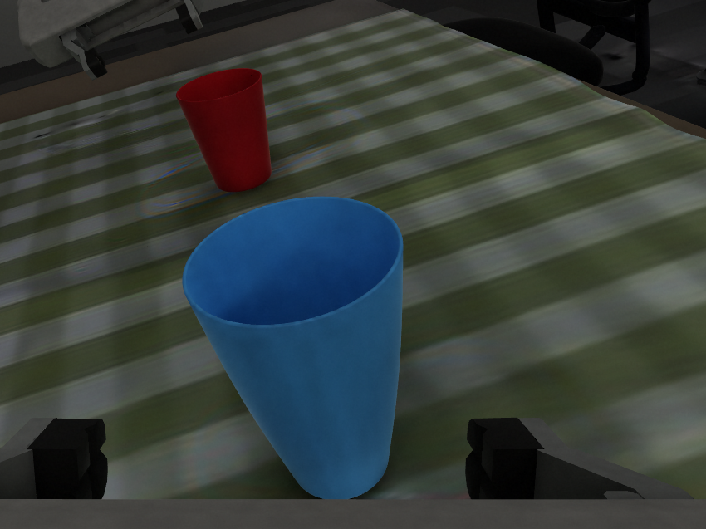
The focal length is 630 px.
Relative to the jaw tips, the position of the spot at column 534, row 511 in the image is lower.
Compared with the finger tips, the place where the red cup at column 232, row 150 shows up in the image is higher.
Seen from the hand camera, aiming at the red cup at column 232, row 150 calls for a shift up.
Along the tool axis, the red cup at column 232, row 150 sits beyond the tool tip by 35.5 cm.
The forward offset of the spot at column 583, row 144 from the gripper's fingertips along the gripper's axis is 33.9 cm.
